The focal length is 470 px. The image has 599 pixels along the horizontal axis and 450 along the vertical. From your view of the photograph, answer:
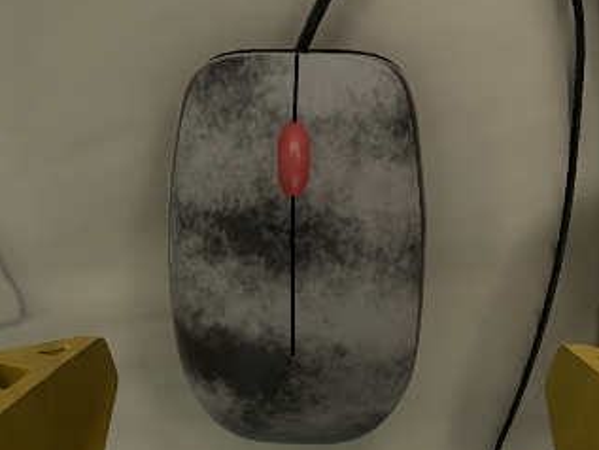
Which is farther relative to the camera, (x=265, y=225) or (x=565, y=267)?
(x=565, y=267)

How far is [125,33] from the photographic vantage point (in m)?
0.10

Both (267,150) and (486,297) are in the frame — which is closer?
(267,150)

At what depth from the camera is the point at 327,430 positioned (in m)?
0.11

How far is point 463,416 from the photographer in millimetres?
147

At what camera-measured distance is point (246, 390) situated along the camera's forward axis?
0.10 m

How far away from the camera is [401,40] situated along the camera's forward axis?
103mm

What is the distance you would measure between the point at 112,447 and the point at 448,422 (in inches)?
5.01

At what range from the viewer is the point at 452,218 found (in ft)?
0.39

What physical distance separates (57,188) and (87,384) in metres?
0.06

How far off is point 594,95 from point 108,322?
6.14 inches

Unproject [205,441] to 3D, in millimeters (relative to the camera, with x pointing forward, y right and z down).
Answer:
(156, -35, 78)

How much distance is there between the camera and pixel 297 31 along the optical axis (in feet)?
0.34

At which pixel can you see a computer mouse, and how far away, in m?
(335, 265), 0.088 m

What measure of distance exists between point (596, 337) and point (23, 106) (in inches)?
7.54

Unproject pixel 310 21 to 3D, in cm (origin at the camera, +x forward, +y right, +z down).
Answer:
(9.1, 0.2, -4.2)

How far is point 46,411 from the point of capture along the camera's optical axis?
2.71 inches
